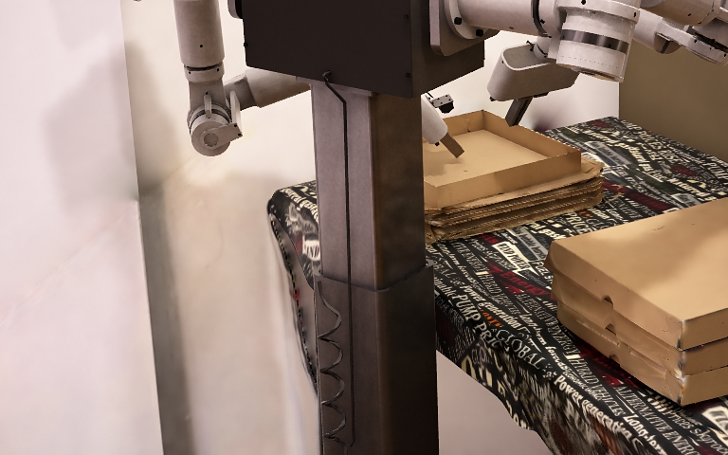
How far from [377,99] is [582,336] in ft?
1.504

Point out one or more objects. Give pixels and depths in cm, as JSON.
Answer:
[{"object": "brown pizza box", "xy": [682, 247], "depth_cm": 240.3}]

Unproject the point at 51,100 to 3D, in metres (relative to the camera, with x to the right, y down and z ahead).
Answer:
(-0.538, -0.218, 2.886)

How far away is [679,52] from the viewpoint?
3.246m

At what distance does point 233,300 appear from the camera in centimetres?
319.4

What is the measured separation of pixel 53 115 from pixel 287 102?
450mm

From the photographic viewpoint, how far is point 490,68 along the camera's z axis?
3.293 meters

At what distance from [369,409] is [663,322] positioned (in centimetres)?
53.2

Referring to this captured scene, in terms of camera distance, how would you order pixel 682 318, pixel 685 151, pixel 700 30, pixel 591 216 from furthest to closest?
pixel 685 151 > pixel 591 216 > pixel 700 30 > pixel 682 318

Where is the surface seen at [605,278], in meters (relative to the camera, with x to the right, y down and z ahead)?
(0.336, 0.071, 2.337)

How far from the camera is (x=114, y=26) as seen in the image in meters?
2.895

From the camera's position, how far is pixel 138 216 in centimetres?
303.5

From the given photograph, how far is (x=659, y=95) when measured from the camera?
3334 mm

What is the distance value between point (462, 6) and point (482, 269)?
62.4 cm

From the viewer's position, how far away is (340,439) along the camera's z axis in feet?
8.594

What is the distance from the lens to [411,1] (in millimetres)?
2231

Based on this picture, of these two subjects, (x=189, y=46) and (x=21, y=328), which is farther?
(x=21, y=328)

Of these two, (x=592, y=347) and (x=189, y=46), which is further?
(x=189, y=46)
